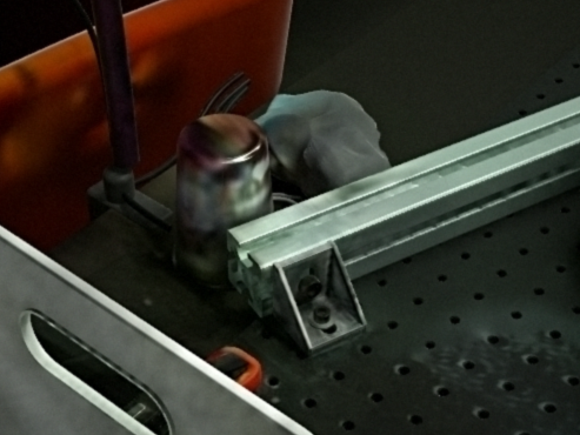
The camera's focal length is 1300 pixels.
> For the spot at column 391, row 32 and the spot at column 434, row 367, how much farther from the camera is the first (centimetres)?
29cm
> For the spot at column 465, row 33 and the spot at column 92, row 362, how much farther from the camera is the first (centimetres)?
27cm
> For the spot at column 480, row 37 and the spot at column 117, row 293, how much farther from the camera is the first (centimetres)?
22cm
